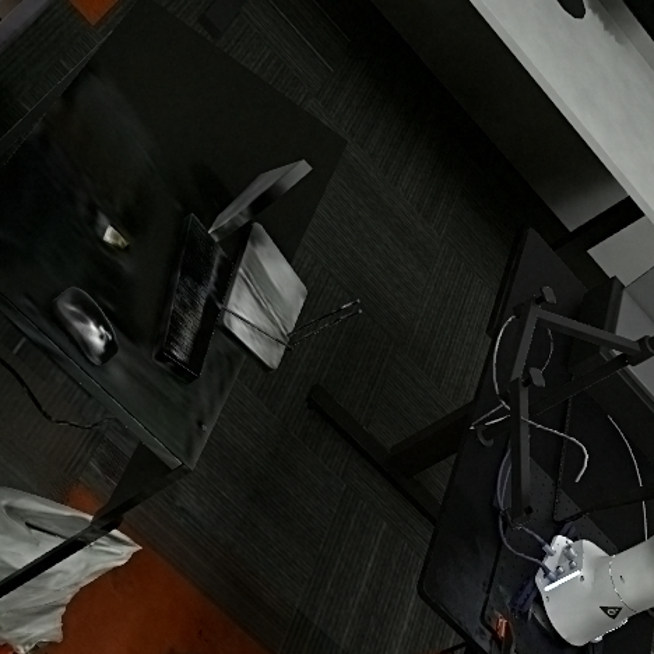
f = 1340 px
- 0.03 m: is the computer mouse wider than that? Yes or no?
- yes
- What's the real length of the computer mouse, longest dimension? Roughly is fine. Use a full sentence.
- The estimate for the length of the computer mouse is 0.1 m.
- Roughly how far is the computer mouse seen at column 92, row 336 from the dark keyboard seen at column 204, row 266 in the actual scene? Roughly is fine. Use a full sentence.
- A straight line from the computer mouse seen at column 92, row 336 to the dark keyboard seen at column 204, row 266 would be 0.3 m long.
